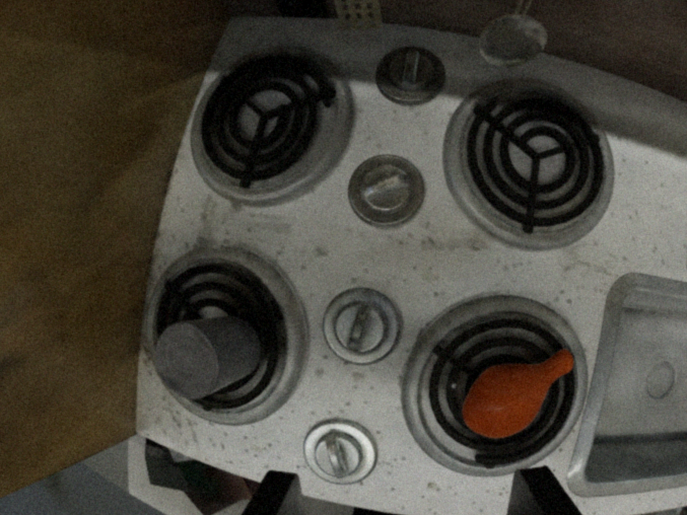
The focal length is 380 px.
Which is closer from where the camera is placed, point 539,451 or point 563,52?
point 539,451

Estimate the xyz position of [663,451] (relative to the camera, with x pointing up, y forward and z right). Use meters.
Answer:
(-0.199, 0.239, 0.299)

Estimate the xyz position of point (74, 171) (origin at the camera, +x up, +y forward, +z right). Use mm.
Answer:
(49, 189, -167)

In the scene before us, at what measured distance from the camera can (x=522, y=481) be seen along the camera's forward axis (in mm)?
62

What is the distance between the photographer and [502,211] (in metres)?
0.229

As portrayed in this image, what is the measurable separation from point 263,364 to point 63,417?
15.4 centimetres

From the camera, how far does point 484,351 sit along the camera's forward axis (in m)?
0.234

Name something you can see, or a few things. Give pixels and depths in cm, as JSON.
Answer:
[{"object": "hanging utensil", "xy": [516, 46], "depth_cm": 18.6}, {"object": "stove knob", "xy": [343, 460], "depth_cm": 23.7}, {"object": "orange toy", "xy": [501, 411], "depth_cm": 19.2}, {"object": "sink", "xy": [663, 433], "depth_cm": 25.9}, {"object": "dark grey cylinder", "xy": [199, 356], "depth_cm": 18.9}]

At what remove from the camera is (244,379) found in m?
0.248

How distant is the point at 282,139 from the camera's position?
0.882 ft

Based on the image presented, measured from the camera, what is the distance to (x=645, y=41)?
18.3 cm

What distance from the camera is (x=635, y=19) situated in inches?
6.64

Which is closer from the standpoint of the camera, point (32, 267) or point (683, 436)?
point (32, 267)

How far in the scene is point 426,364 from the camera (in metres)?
0.238

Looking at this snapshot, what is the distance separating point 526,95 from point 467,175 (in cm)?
8.3

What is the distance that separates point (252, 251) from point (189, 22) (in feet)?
0.632

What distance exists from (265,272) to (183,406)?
0.127m

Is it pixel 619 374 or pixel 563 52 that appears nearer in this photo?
pixel 563 52
